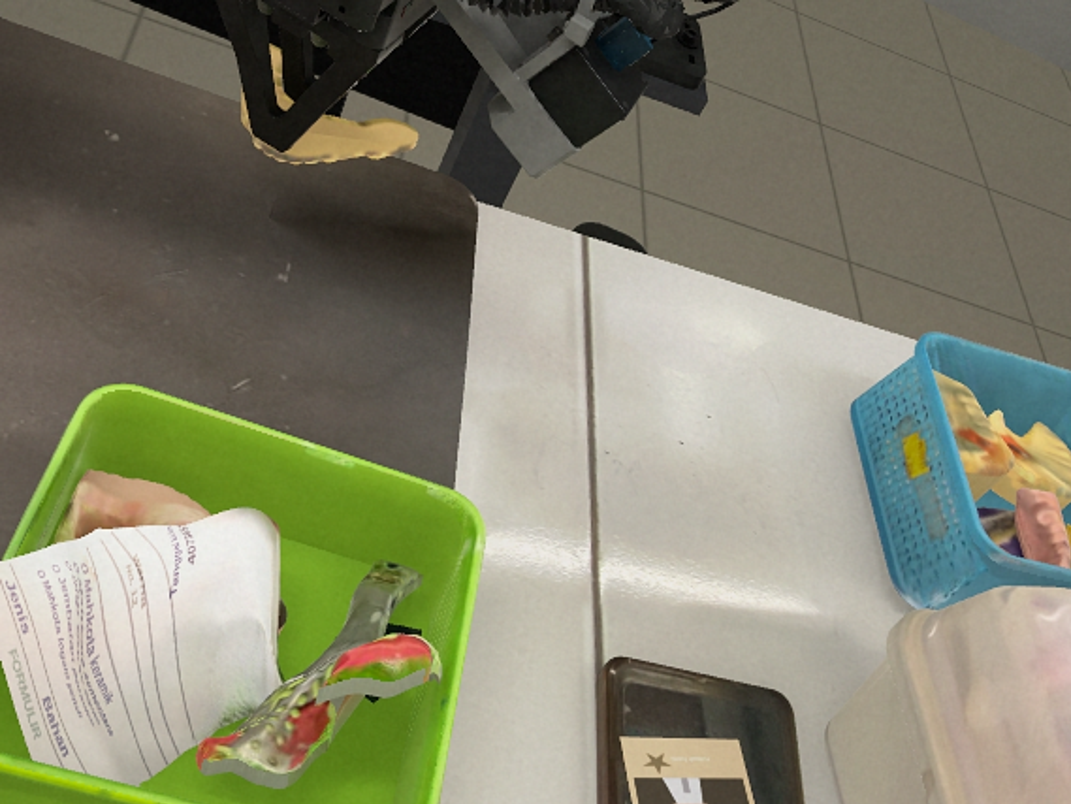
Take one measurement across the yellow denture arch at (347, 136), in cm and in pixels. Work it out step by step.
Actual span: about 6.8 cm
Edges: (254, 144), (415, 131)
Span in the image = sqrt((415 - 254)^2 + (144 - 131)^2) = 162 px
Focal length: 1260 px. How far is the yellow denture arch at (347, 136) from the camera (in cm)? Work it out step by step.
Depth = focal length * actual span / span in the image = 1260 * 6.8 / 162 = 52.9 cm
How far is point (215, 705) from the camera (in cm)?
41.1
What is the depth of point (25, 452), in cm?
45.5
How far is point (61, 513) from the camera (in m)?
0.434
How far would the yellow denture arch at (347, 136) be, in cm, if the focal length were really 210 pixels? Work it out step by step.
Depth = focal length * actual span / span in the image = 210 * 6.8 / 162 = 8.8 cm
